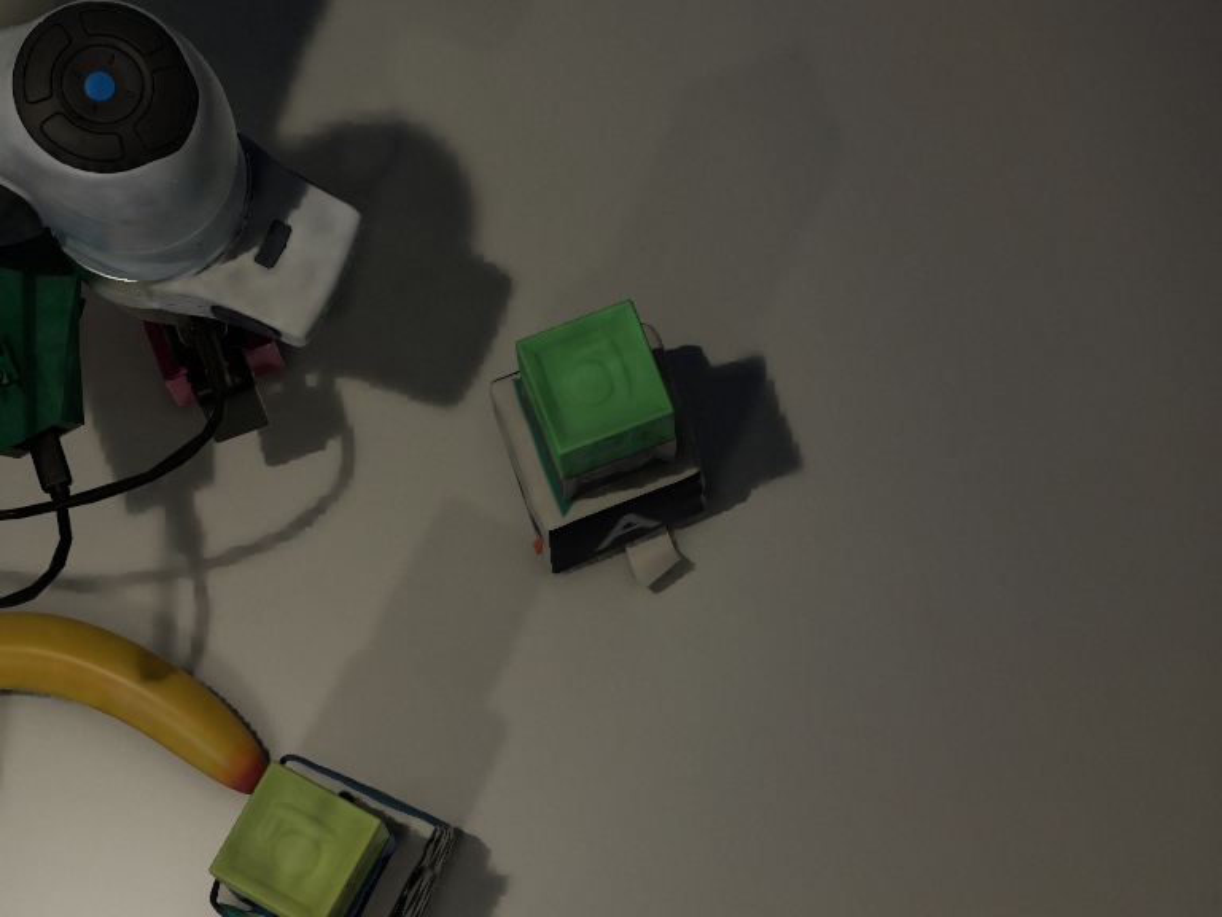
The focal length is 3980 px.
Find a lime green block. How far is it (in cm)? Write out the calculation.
Position in the image: (311, 827)
Opposite edges: (266, 908), (333, 793)
Size in the image = sqrt((333 - 266)^2 + (908 - 793)^2) = 133 px
Real size ≈ 5.5 cm
Depth = focal length * real size / size in the image = 3980 * 5.5 / 133 = 164.6 cm
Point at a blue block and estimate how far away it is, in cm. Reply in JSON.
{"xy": [389, 850], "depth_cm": 175.6}
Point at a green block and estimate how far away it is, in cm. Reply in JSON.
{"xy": [591, 406], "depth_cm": 170.4}
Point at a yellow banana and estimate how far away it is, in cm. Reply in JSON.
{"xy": [121, 664], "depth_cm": 183.4}
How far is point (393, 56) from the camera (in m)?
1.928
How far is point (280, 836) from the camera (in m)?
1.670
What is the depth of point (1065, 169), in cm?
190.9
